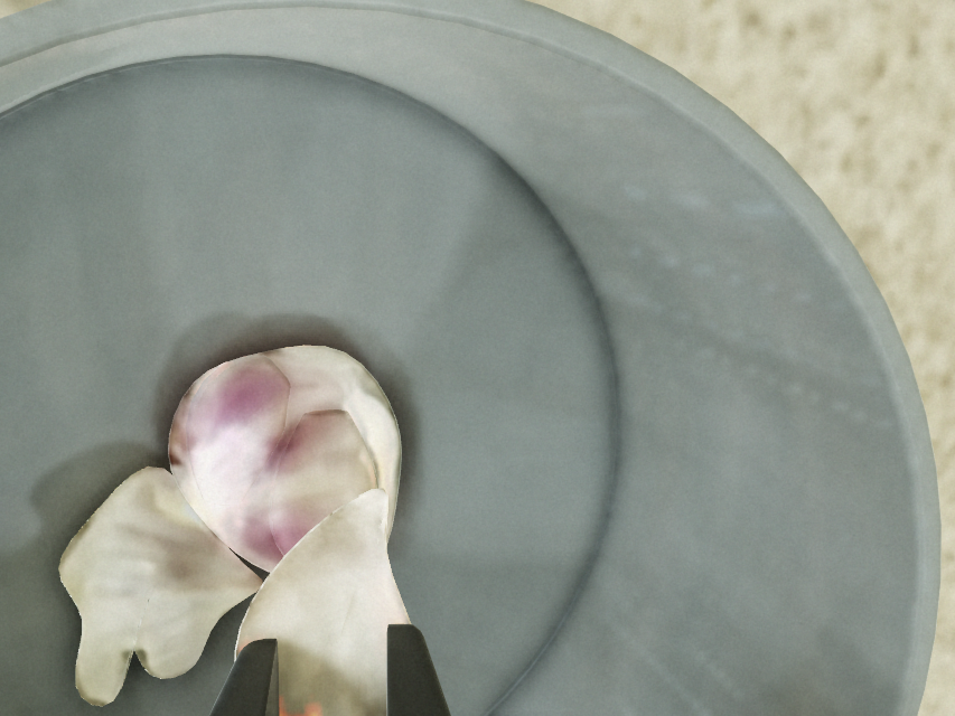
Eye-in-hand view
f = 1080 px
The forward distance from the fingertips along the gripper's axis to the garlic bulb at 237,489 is 6.6 cm.
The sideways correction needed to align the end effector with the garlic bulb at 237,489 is 2.1 cm left.
